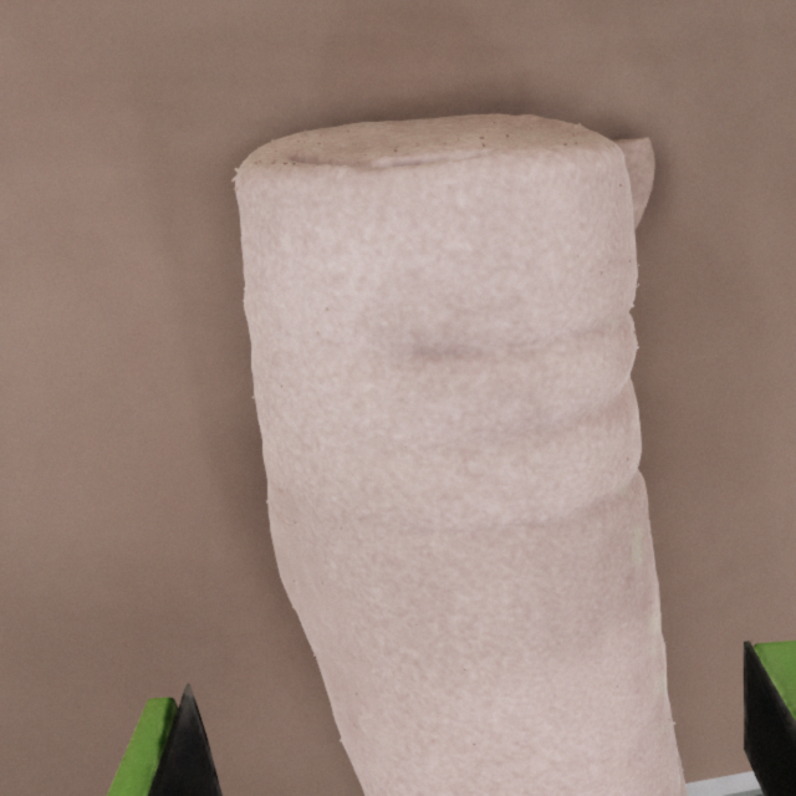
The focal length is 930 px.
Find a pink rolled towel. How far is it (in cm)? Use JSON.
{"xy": [432, 423], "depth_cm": 18.2}
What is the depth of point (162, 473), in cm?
27.4
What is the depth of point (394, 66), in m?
0.229
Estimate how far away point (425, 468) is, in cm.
18.7
